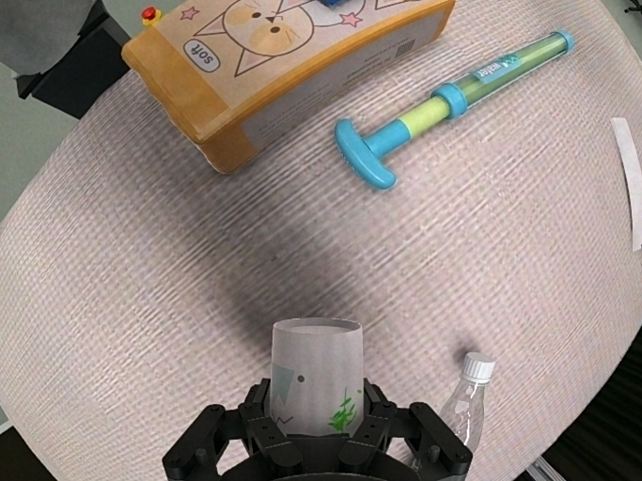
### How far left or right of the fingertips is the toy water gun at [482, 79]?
164 mm right

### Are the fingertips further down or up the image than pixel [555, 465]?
up

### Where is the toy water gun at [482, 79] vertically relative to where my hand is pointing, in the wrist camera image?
264 mm up

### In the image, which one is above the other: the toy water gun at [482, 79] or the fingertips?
the toy water gun at [482, 79]

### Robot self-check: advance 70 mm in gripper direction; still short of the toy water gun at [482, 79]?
no

